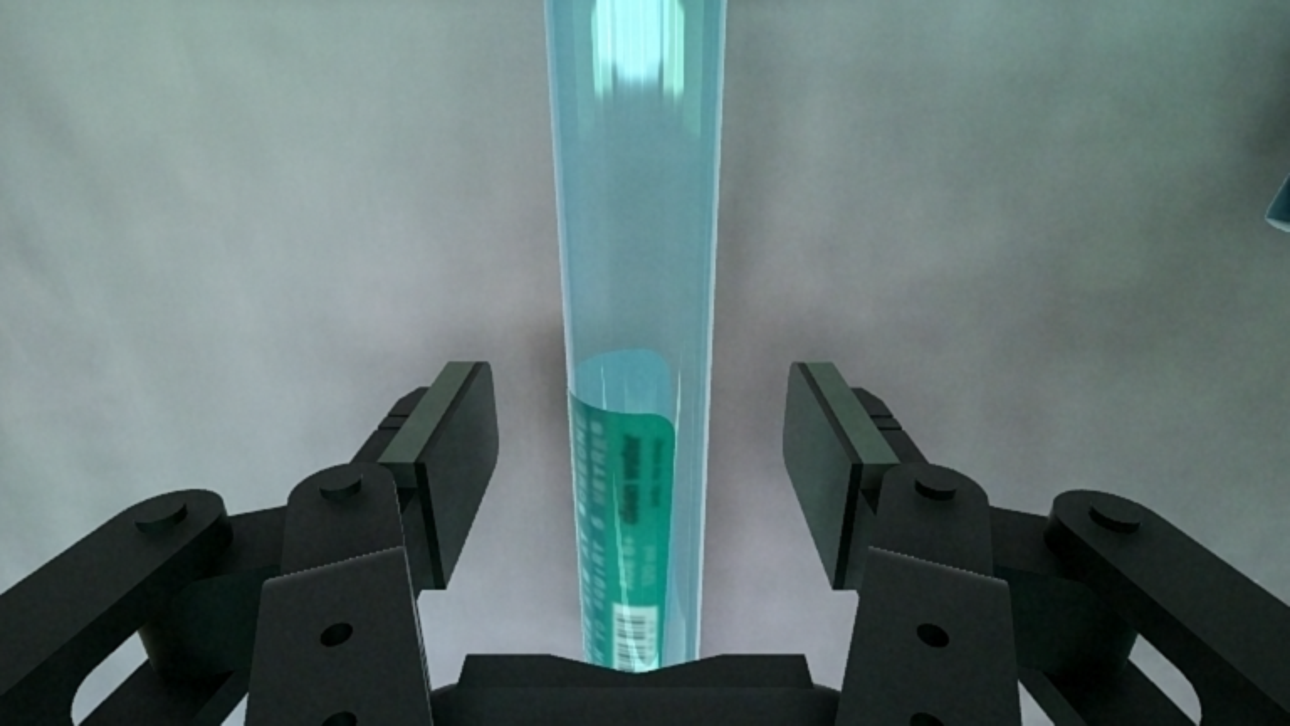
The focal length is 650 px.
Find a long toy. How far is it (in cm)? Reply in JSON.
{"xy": [637, 573], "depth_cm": 13.3}
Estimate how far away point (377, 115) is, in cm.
12.7
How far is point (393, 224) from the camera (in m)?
0.135
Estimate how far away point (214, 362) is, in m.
0.148
